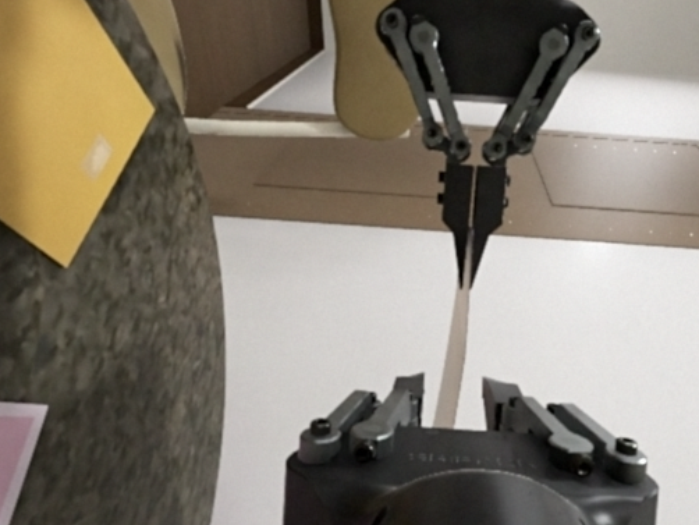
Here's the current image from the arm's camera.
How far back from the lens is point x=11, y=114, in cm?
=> 24.9 cm.
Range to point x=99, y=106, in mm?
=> 300 mm.
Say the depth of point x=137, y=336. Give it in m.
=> 0.355 m.
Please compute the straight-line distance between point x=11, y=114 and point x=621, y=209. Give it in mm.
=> 1366 mm.
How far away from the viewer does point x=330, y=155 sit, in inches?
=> 62.7 in.
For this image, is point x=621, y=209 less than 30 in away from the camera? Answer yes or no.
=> No.
